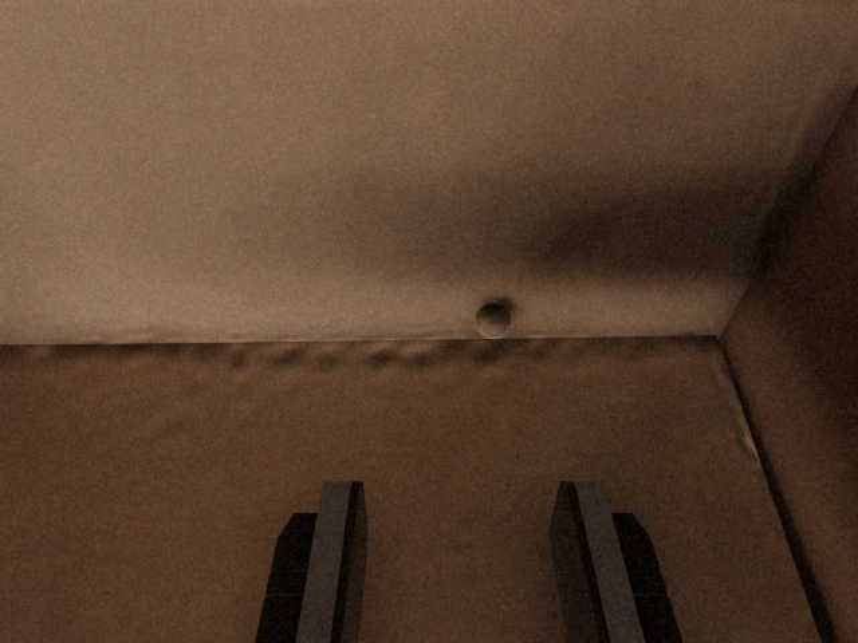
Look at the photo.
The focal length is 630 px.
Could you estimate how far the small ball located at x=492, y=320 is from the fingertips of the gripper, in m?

0.068m.

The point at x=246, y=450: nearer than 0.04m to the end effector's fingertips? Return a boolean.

False

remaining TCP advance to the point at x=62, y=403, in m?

0.056m.

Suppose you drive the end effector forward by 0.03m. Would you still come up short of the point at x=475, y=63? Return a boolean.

True

